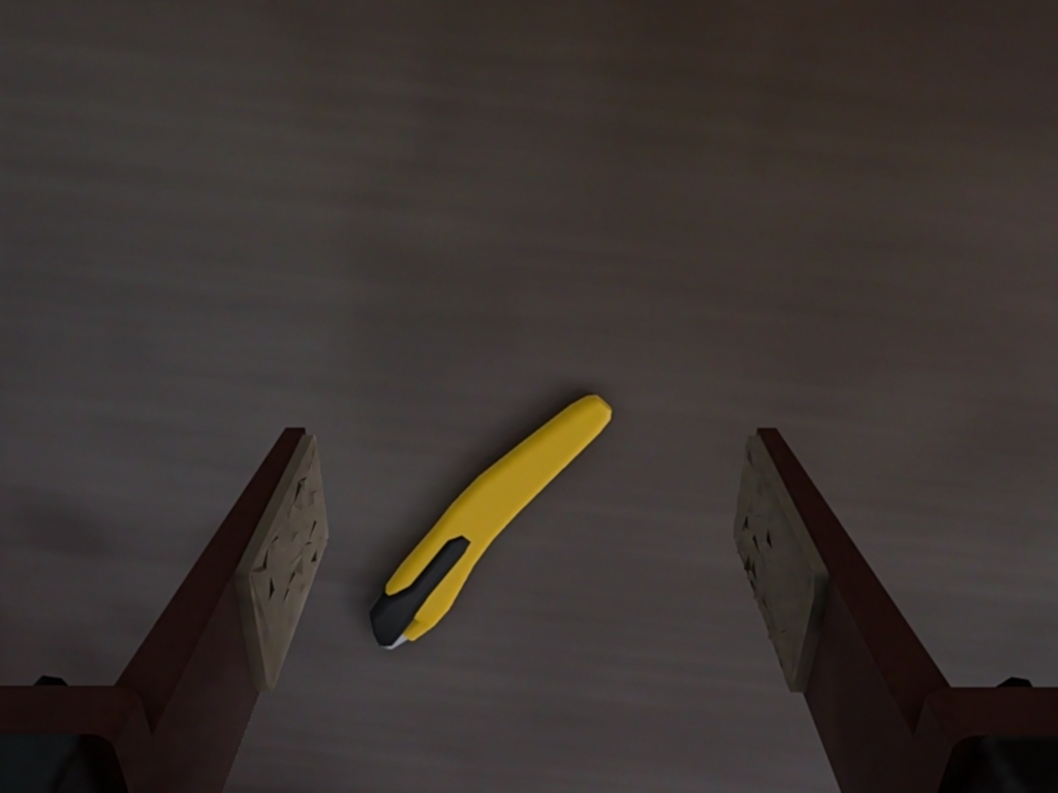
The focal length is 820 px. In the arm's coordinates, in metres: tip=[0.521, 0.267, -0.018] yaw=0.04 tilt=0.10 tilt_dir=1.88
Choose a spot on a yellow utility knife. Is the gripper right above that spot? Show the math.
Yellow utility knife: at (440, 548)
Going straight down, the gripper lands at: (538, 348)
Error right in the picture: about -0.028 m
Error up in the picture: about -0.059 m
Picture right, in the arm's axes = (cos(yaw), sin(yaw)) = (cos(0.04), sin(0.04)) = (0.999, 0.040)
Picture up, in the arm's axes = (-sin(yaw), cos(yaw)) = (-0.040, 0.999)
Move = error right * picture right + error up * picture up = -0.028 * (0.999, 0.040) + (-0.059) * (-0.040, 0.999) = (-0.026, -0.060) m
Target = tip + move = (0.521, 0.267) + (-0.026, -0.060) = (0.495, 0.207) m
Length of the move = sqrt((-0.026)^2 + (-0.060)^2) = 0.065 m
Lined up (within 0.02 m)? 0.065 >= 0.02, so no
